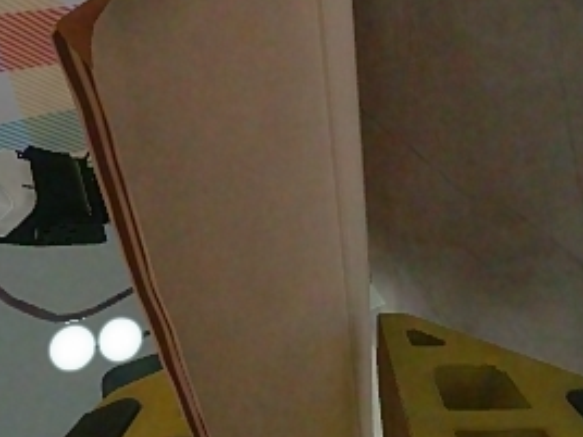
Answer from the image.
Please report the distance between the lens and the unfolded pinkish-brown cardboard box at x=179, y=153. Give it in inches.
~0.9in
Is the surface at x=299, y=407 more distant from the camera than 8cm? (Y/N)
N
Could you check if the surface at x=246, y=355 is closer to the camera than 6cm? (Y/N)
Y
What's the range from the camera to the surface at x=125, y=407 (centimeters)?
~6.8cm
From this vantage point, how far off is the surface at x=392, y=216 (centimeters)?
~19.1cm
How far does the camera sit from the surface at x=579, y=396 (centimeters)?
~6.4cm
